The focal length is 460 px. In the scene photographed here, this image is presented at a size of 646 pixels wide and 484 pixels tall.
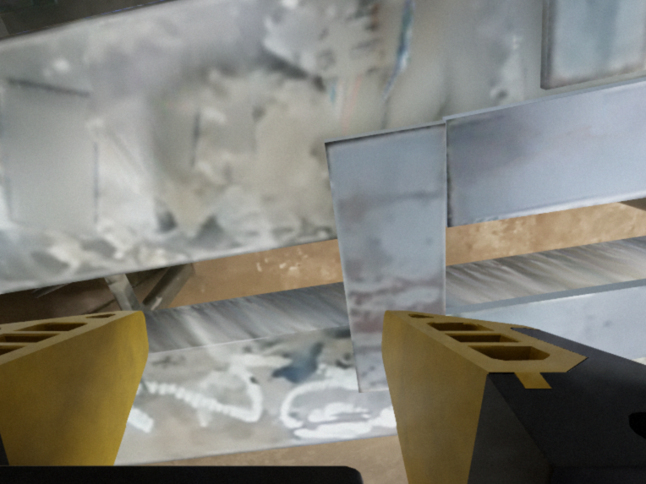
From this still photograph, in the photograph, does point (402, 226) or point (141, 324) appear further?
point (402, 226)

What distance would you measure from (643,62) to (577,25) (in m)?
0.026

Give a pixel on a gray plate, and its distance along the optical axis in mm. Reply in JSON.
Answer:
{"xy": [396, 240], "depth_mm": 183}

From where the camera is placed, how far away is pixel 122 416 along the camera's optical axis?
0.110 meters

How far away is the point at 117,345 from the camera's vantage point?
107 mm

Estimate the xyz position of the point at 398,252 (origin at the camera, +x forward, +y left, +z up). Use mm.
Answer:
(186, -30, -4)

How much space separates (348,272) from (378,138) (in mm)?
56

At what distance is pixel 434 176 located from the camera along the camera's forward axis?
0.563 ft

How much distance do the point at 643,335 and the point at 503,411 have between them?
0.188 metres

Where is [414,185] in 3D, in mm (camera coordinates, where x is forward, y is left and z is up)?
(173, -33, 21)

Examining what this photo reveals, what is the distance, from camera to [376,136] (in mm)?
164

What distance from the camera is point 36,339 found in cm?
8.9

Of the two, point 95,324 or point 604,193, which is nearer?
point 95,324

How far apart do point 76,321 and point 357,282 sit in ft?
0.373

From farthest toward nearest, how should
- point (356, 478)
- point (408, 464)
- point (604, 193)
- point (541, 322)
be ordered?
point (541, 322) → point (604, 193) → point (408, 464) → point (356, 478)

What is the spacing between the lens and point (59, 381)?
0.082m

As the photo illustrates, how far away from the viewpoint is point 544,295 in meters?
0.202

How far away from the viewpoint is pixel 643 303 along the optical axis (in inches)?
7.93
